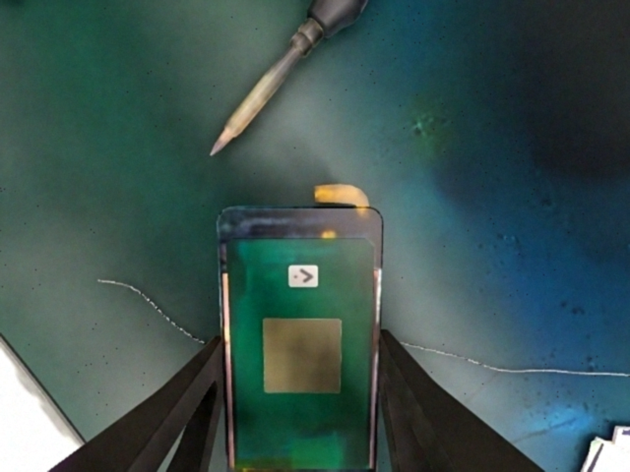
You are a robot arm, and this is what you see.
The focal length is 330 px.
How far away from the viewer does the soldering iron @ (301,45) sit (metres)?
0.14 metres

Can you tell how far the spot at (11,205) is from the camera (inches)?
6 inches

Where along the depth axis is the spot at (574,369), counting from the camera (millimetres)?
175 millimetres

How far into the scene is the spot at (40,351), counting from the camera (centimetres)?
17 centimetres

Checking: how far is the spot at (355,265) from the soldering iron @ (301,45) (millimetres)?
96 millimetres

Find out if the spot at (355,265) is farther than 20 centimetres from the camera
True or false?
False

